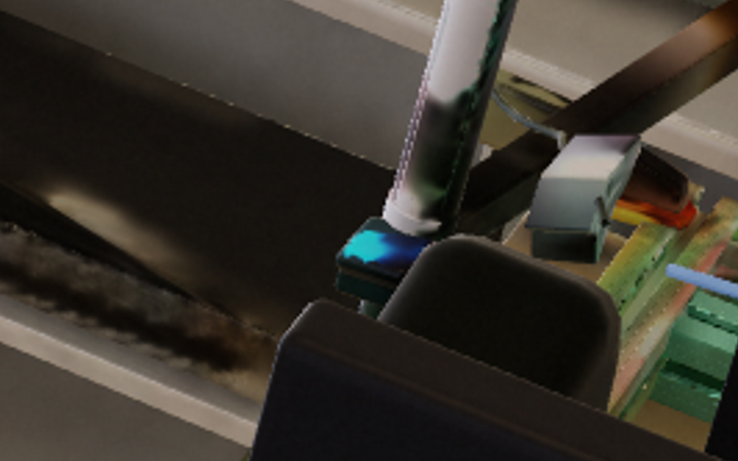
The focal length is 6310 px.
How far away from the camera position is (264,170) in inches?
138.33

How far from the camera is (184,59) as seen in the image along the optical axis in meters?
3.66

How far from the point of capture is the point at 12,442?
12.009 ft

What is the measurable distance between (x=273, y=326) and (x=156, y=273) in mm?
72

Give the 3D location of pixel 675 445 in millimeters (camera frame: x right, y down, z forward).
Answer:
(83, 58, 1706)

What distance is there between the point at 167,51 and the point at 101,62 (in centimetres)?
9.3

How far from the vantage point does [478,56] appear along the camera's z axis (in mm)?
2417

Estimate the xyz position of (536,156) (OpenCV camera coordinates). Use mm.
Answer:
(67, -29, 2512)

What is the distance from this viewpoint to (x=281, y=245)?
3.45 metres

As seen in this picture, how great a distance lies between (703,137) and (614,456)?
4.814ft

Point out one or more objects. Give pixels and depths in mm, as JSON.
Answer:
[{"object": "flat black box", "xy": [56, 193], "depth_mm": 3450}]

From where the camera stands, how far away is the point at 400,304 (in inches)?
89.82

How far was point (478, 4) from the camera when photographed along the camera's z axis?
240.5 cm

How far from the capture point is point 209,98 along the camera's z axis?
356.6 cm
